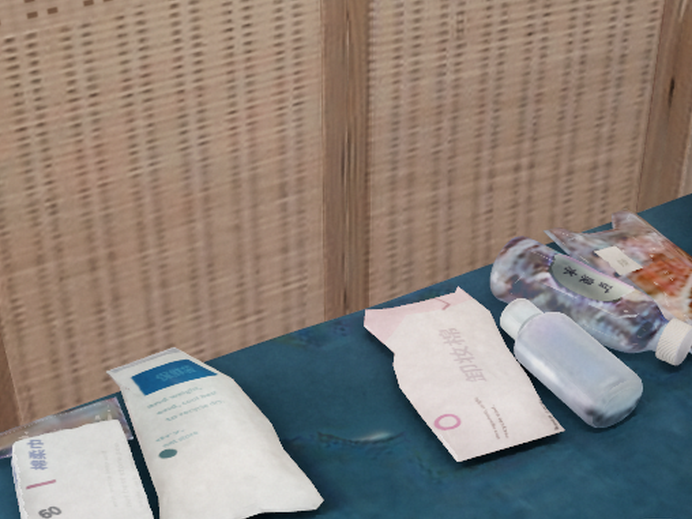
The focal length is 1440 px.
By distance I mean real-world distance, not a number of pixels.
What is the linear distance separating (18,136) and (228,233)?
0.317 m

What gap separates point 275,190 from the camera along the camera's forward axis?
1832 mm

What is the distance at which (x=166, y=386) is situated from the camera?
1.026m

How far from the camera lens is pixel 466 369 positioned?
1.040 meters

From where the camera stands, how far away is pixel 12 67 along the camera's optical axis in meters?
1.579

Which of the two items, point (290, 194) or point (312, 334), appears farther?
point (290, 194)

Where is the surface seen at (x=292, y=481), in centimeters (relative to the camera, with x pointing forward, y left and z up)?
(95.8, 3.5, -14.7)

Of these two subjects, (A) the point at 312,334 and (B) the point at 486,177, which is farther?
(B) the point at 486,177

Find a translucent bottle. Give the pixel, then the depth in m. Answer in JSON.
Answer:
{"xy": [541, 346], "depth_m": 1.041}

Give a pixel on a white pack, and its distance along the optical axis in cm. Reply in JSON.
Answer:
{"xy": [74, 507], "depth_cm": 92.8}

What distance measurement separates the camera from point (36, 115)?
162.6 cm

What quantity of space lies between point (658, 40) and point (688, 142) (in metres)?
0.180

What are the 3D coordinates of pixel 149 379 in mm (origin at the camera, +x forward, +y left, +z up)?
(1036, 139, -85)

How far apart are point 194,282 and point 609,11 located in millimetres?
646

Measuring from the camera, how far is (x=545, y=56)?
1.882m

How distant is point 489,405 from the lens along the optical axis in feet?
3.318

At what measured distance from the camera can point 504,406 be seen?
1.011 meters

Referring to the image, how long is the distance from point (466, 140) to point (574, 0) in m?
0.230
